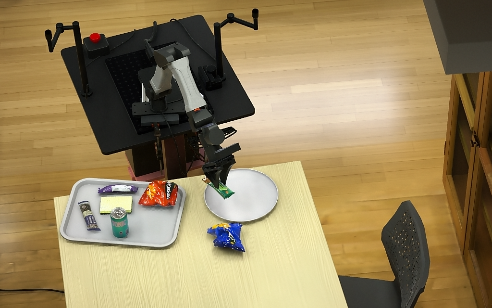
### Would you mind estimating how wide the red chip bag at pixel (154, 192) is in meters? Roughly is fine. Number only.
0.1

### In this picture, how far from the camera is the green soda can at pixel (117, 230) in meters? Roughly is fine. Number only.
4.4

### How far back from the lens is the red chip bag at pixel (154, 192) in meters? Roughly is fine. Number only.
4.6

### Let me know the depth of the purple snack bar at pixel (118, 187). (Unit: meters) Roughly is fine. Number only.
4.6

